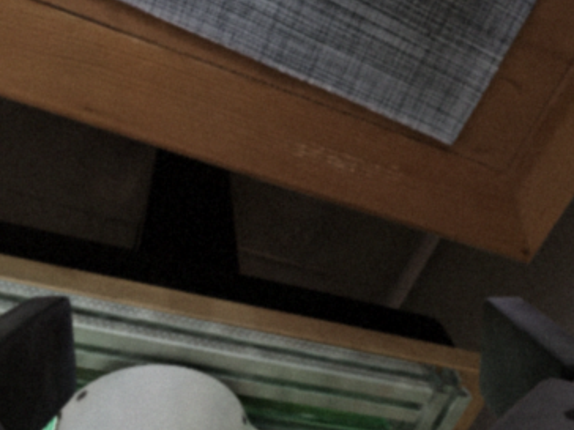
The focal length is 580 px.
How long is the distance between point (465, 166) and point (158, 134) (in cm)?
28.2

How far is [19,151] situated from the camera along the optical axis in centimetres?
110.5

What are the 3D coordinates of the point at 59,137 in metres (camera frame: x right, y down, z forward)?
(-0.432, -0.146, 1.101)

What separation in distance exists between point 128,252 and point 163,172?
0.21 m

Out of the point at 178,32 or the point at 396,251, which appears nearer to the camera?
the point at 178,32

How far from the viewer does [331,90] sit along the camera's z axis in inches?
19.18

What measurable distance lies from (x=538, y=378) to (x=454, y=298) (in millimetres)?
1123

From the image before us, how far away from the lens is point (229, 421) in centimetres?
42.3

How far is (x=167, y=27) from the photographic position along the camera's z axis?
1.481 ft

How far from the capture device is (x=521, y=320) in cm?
10.0

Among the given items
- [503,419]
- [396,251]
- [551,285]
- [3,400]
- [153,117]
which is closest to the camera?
[503,419]

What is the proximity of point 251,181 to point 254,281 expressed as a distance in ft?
2.16

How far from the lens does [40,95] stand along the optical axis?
0.46 meters

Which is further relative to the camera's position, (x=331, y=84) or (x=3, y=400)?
(x=331, y=84)

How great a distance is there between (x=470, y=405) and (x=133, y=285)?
339 millimetres

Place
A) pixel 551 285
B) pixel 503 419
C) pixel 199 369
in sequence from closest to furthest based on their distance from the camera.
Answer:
pixel 503 419 → pixel 199 369 → pixel 551 285

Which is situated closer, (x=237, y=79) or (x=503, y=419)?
(x=503, y=419)

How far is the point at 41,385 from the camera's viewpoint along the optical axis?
105mm

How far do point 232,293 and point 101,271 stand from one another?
0.375 ft

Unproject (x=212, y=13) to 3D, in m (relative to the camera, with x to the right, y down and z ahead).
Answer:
(-0.058, -0.155, 0.446)

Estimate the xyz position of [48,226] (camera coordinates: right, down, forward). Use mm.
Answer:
(-488, 23, 1183)

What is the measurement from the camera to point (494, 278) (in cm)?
106.7

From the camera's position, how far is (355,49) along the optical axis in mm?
474
